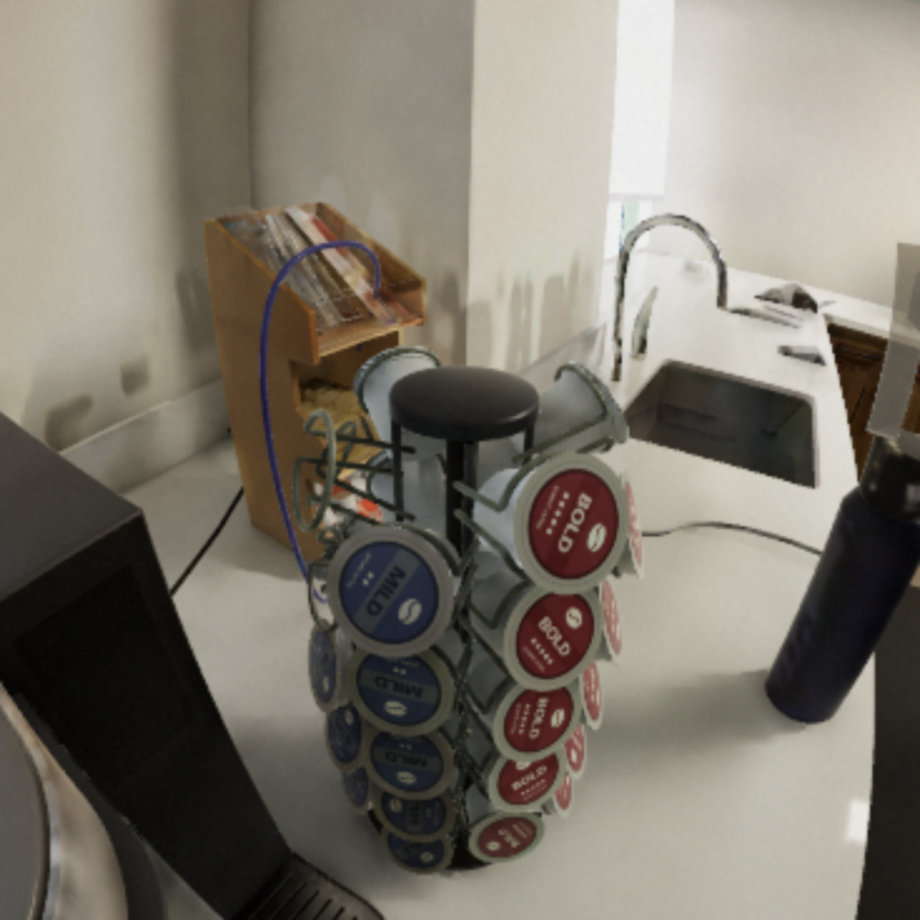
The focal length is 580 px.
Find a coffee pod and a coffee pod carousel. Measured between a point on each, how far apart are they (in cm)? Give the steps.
Coffee pod: at (409, 605), depth ≈ 20.4 cm
Coffee pod carousel: at (490, 412), depth ≈ 22.6 cm
Offset in the image plane ≈ 7.7 cm
Depth offset = 22.6 − 20.4 = 2.2 cm
Straight-line distance = √(offset in the image plane² + depth offset²) = √(7.7² + 2.2²) = 8.0 cm
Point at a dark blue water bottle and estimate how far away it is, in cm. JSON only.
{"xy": [863, 567], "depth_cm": 38.4}
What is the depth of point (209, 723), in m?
0.237
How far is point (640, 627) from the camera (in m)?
0.589
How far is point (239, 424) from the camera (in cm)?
64.0
